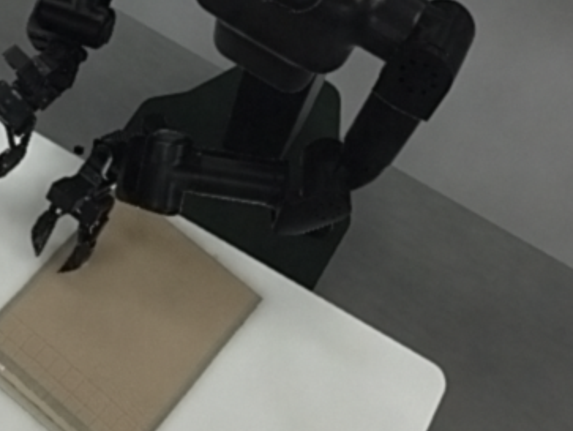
Input: What's the distance between pixel <38, 106> and pixel <415, 420>? Use m.
Output: About 0.84 m
Input: For this image, determine the depth of pixel <141, 51>. Use m.
Output: About 2.52 m
Input: Work out which of pixel <415, 420> and pixel <401, 8> is closer to the camera.
Output: Pixel <401, 8>
Input: Is pixel <38, 106> more than 0.81 m from where the picture was taken? Reply YES or NO.
Output: YES
